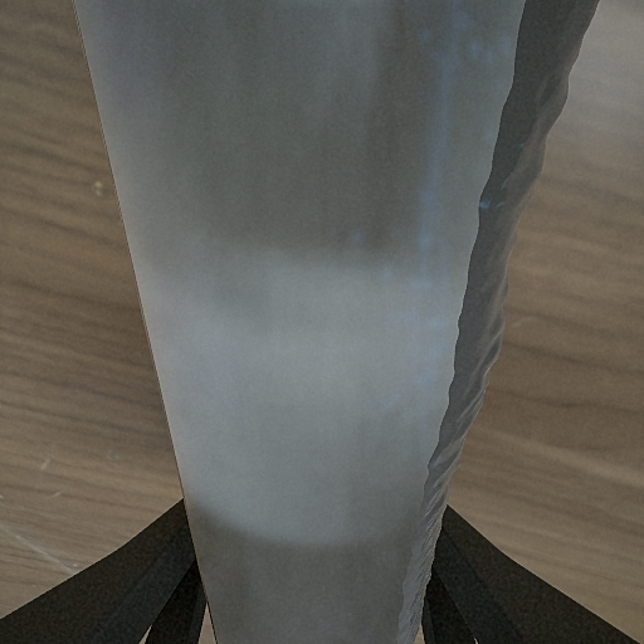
Report the depth value at pixel (262,69). Tell me briefly. -> Maybe 0.031 m.
Distance of pixel (437,216) from the lens? Tell me briefly. -> 0.039 m.
What depth would a depth sensor at the camera report for pixel (247,590)? Tell me briefly. -> 0.070 m from the camera.
How far is pixel (152,449) from me, looking through this camera? Tell me briefly. -> Roughly 0.164 m.
Which sits in front relative to the camera, pixel (537,413) or pixel (210,473)? Answer in a sentence. -> Pixel (210,473) is nearer.
How far into the scene is pixel (375,596), counting from the camera? Tell me briefly. -> About 0.071 m.
what is distance between pixel (262,69) and pixel (152,449)
Tell me briefly. -> About 0.155 m apart.
